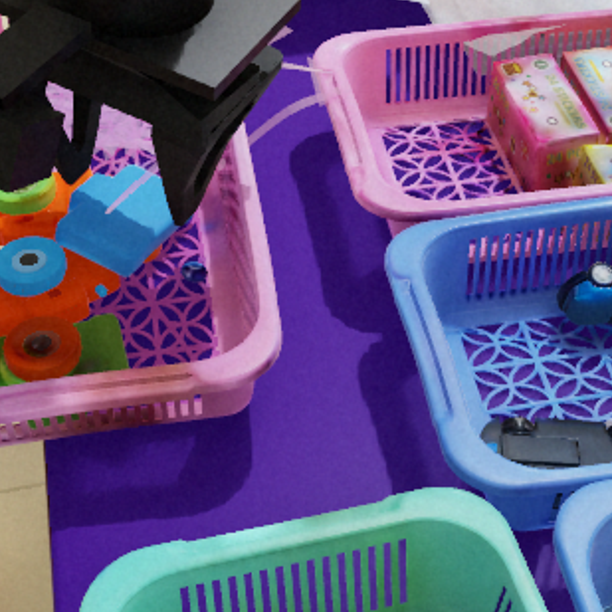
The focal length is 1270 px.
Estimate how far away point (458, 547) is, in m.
0.401
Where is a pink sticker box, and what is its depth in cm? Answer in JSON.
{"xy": [547, 115], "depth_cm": 57.1}
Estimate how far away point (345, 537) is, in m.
0.390
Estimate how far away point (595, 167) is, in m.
0.547
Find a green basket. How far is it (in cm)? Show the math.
Location: (133, 603)
Opposite edges: (83, 597), (540, 597)
Size in the image = 540 - 83 = 457 px
True size ≈ 13.4 cm
Distance from the camera = focal length * true size / size in the image = 1270 * 13.4 / 457 = 37.2 cm
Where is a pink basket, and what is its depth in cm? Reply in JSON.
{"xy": [107, 401], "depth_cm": 42.9}
